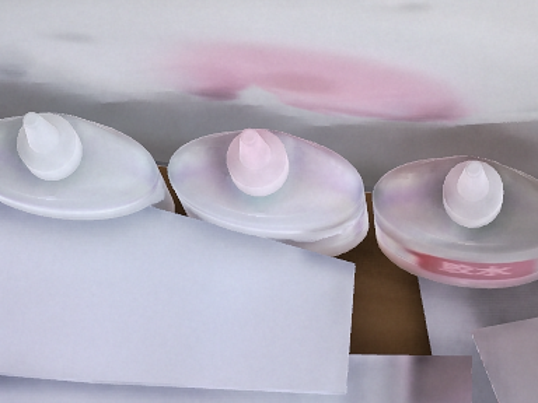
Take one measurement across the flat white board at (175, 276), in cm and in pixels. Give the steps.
Actual size ~ 4.6 cm
Endpoints: (170, 386), (178, 214)
Apparent size = sqrt((178 - 170)**2 + (386 - 214)**2) = 172 px
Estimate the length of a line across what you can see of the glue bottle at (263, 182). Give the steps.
Actual size ~ 5.3 cm
Endpoints: (171, 158), (366, 210)
Apparent size = sqrt((366 - 171)**2 + (210 - 158)**2) = 202 px
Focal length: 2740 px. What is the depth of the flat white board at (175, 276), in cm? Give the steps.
Depth = focal length * actual size / apparent size = 2740 * 4.6 / 172 = 73.3 cm
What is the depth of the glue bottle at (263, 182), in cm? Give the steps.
Depth = focal length * actual size / apparent size = 2740 * 5.3 / 202 = 71.9 cm
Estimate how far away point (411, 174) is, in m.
0.695
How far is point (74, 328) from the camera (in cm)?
71.1
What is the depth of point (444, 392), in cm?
71.0
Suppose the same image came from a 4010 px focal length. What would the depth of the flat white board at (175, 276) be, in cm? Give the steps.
Depth = focal length * actual size / apparent size = 4010 * 4.6 / 172 = 107.2 cm
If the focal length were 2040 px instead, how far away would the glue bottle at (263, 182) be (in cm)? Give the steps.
Depth = focal length * actual size / apparent size = 2040 * 5.3 / 202 = 53.5 cm
